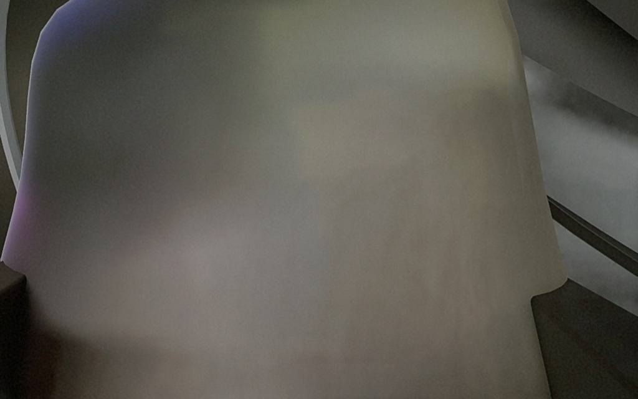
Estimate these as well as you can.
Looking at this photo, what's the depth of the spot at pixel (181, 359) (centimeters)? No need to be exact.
It's 9 cm away.
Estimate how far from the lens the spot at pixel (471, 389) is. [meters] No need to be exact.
Estimated at 0.08 m.
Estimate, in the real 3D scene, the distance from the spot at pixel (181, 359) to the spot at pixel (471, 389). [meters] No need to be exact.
Roughly 0.04 m in a straight line.
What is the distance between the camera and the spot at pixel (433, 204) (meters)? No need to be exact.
0.09 m.
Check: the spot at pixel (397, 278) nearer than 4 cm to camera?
No
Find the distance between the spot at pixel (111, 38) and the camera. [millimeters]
Depth: 102 mm.
